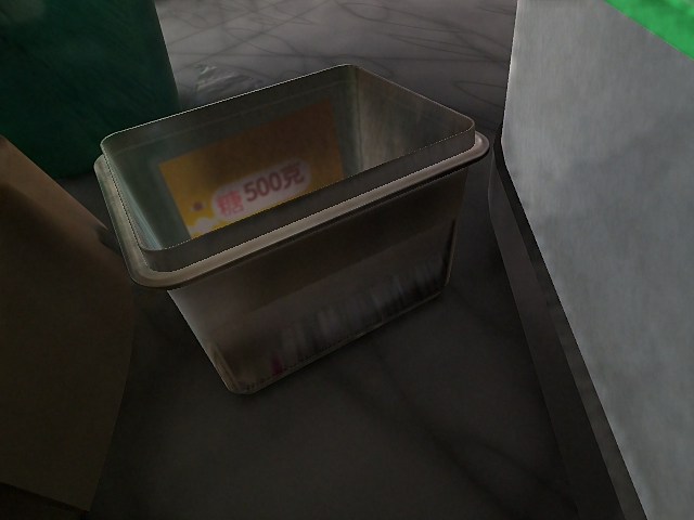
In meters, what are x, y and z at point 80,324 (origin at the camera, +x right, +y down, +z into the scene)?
(-0.121, 0.029, 0.213)

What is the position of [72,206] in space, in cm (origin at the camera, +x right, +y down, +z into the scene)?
(-16.8, -3.3, 28.5)

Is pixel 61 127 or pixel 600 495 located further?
pixel 61 127

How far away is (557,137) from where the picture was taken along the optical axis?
19.4 centimetres

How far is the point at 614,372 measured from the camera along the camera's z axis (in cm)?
15.2

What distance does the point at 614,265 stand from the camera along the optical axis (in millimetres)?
149

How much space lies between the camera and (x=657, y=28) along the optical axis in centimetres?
11.7

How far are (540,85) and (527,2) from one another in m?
0.05

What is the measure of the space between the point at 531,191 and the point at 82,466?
0.767ft

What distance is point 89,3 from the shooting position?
1.521 feet

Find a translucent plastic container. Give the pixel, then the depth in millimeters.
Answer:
[295,190], 381 millimeters

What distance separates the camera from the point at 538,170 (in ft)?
0.73

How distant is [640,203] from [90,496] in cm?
21.7

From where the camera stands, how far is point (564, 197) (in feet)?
0.62

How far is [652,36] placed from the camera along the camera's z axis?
4.78 inches

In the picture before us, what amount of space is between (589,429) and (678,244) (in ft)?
0.27

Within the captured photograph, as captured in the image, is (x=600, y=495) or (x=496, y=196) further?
(x=496, y=196)
